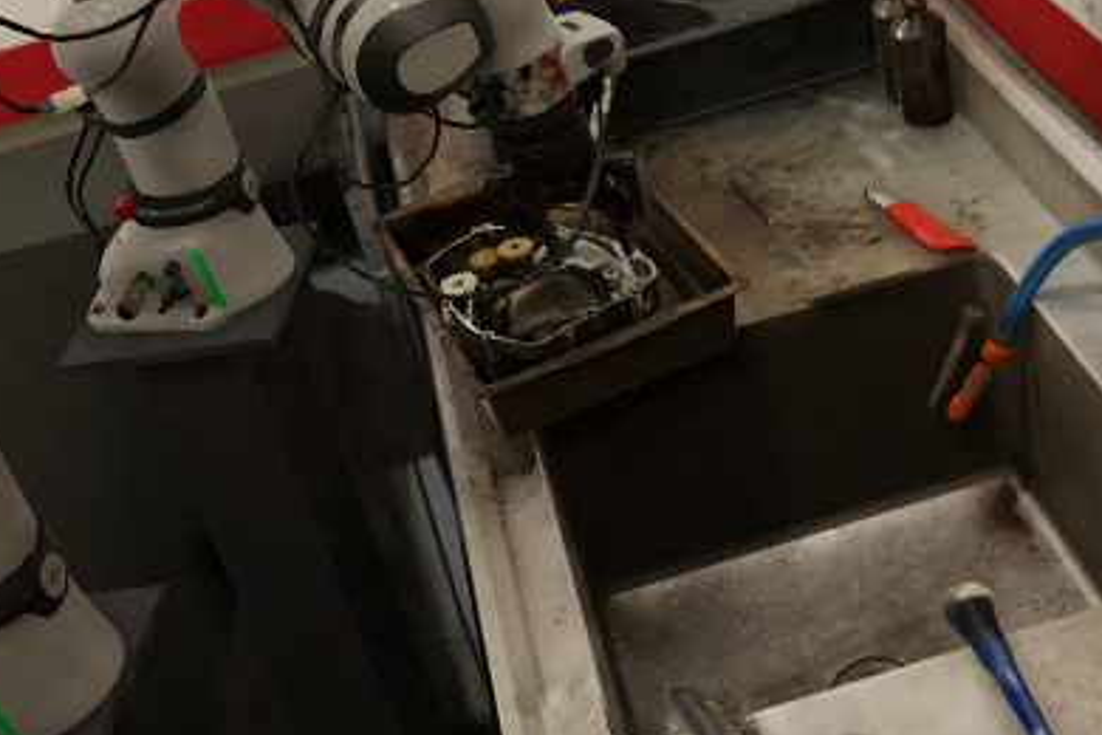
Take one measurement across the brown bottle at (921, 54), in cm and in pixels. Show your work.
Real size ≈ 13.3 cm
Endpoints: (915, 14), (932, 127)
Size in the image = √((932 - 915)² + (127 - 14)²) = 114 px
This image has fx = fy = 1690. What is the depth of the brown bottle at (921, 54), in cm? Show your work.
Depth = focal length × real size / size in the image = 1690 × 13.3 / 114 = 197.2 cm
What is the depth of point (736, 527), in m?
1.800
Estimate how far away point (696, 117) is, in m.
2.070
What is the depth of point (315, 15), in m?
1.330
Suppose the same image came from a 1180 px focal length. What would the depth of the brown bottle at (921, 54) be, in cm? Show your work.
Depth = focal length × real size / size in the image = 1180 × 13.3 / 114 = 137.7 cm
